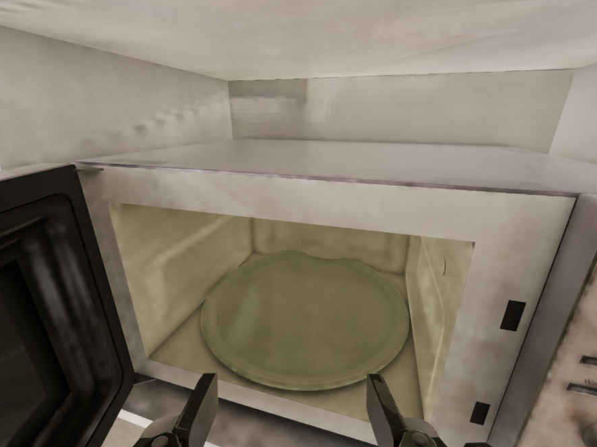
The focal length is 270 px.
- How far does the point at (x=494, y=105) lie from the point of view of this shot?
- The depth is 0.408 m.
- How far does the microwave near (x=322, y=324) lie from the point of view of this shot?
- The depth is 0.368 m.
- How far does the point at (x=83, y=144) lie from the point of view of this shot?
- The depth is 0.290 m.
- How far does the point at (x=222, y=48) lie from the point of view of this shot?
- The depth is 0.285 m.
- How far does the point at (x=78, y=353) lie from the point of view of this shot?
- The depth is 0.254 m.
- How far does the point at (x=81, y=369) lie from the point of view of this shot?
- The depth is 0.259 m.
